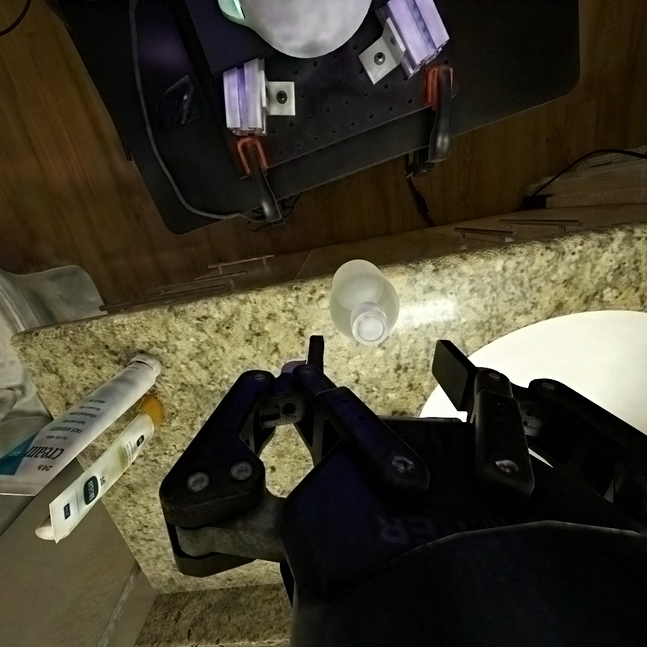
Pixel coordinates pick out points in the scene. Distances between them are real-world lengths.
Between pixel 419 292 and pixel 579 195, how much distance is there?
89.6 cm

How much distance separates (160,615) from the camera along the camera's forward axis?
0.532 m

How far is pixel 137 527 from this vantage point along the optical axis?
503 mm

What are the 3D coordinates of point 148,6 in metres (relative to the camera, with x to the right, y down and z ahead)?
(-0.215, -0.390, 0.356)

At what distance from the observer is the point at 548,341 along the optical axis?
50.4 cm

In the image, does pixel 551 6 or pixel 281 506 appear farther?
pixel 551 6

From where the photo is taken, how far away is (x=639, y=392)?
0.496 m

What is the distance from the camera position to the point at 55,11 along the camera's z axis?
378mm

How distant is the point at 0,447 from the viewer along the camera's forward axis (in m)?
0.837

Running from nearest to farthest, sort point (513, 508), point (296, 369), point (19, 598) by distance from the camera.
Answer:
1. point (513, 508)
2. point (296, 369)
3. point (19, 598)

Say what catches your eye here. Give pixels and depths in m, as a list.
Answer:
- thin white tube (100, 483): 0.317 m

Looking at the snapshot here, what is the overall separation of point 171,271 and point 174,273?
0.012m

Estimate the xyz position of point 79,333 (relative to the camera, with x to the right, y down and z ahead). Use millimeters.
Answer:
(-320, 14, 381)

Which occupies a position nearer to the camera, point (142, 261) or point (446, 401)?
point (446, 401)

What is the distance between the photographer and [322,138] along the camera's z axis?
1.279ft

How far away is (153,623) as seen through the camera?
522mm

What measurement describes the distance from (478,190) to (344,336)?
1.032m

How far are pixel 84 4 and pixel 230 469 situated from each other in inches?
22.84
